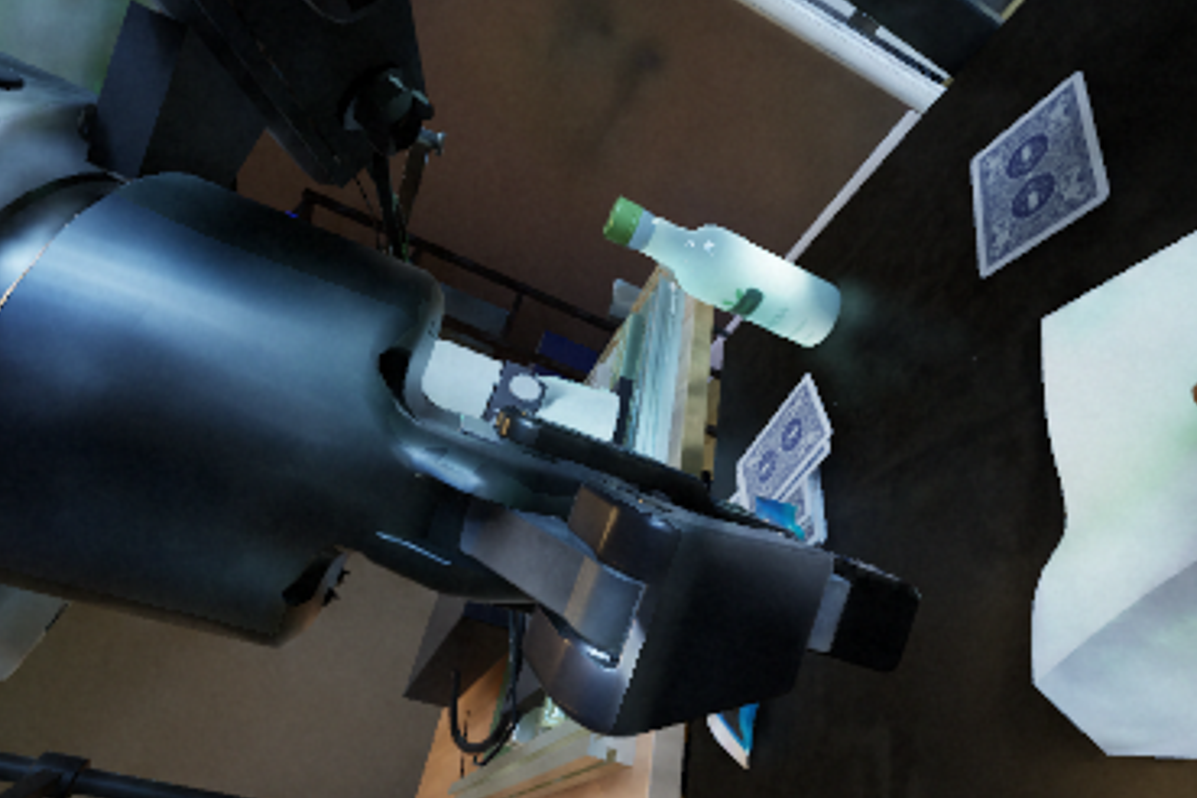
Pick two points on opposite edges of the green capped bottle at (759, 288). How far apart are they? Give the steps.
True size ~ 14.6 cm
Endpoints: (637, 227), (833, 325)
Size in the image = sqrt((833 - 637)**2 + (325 - 227)**2) = 219 px
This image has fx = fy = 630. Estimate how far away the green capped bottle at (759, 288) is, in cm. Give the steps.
Depth = focal length * true size / size in the image = 630 * 14.6 / 219 = 42.0 cm
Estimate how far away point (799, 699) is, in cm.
31.5
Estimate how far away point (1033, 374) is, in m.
0.258
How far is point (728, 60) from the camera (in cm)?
177.7
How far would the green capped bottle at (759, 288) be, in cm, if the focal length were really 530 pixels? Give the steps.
Depth = focal length * true size / size in the image = 530 * 14.6 / 219 = 35.3 cm
